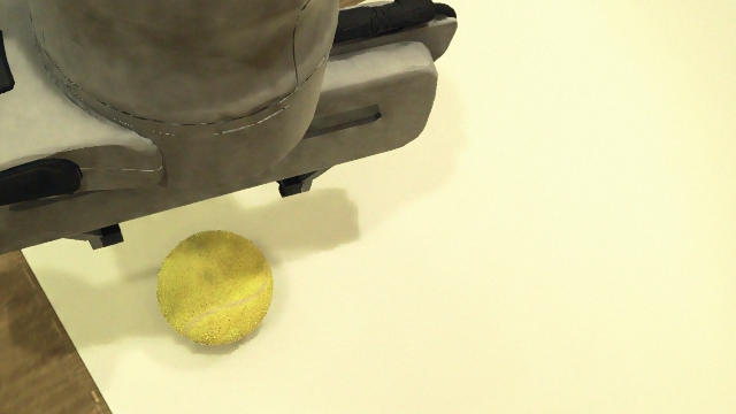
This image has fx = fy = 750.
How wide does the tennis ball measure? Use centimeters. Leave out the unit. 6.2
